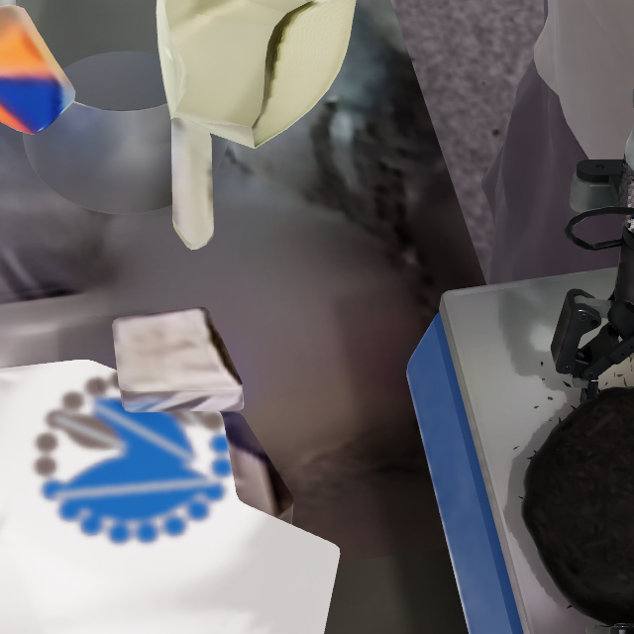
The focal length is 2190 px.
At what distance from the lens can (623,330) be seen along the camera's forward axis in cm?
157.4

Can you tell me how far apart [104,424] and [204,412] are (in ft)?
0.266

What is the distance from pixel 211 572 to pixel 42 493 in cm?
14.9

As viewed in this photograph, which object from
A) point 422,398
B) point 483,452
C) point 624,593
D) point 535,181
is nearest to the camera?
point 624,593

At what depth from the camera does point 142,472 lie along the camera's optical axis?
1.735 meters

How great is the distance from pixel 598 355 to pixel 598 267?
52.3 cm

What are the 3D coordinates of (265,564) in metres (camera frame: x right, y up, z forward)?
(-0.040, -0.191, 1.699)

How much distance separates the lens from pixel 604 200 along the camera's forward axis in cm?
159.3

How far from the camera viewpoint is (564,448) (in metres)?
1.580

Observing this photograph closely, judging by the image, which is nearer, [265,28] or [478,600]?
[478,600]

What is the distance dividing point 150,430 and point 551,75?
534 millimetres

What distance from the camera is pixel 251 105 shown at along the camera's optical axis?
1.804m

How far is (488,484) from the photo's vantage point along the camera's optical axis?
5.280ft

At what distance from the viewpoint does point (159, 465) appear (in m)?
1.740

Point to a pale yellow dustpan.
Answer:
[209,68]

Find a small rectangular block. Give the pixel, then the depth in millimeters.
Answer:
(168,356), 1755 millimeters

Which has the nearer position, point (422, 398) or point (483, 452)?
point (483, 452)

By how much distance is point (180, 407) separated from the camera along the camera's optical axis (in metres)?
1.761

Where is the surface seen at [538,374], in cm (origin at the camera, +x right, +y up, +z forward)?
(16.7, -4.4, 165.5)
